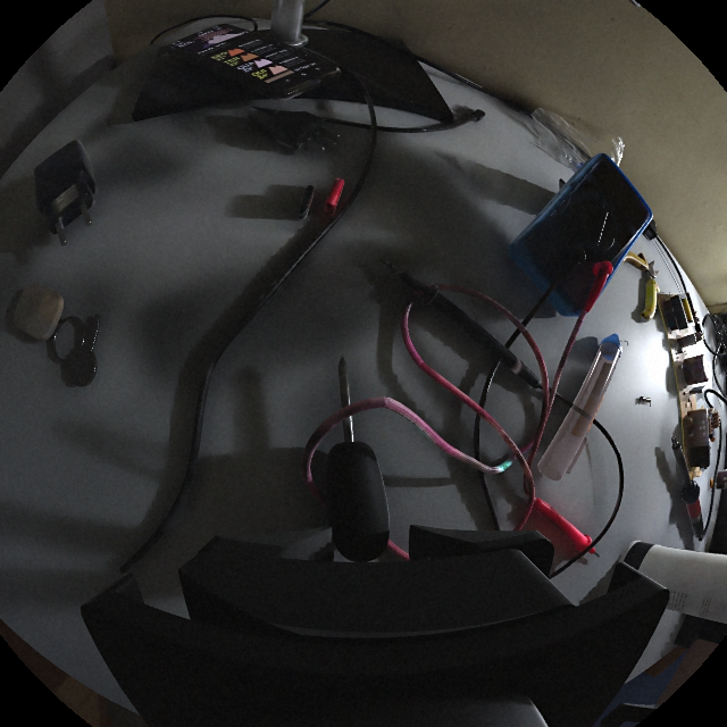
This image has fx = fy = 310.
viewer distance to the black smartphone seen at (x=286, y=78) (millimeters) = 158
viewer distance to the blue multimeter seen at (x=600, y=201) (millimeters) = 152
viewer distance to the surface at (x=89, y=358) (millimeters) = 115
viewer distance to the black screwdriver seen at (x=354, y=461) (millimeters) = 117
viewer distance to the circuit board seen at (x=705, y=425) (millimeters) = 201
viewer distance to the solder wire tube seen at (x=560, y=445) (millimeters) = 154
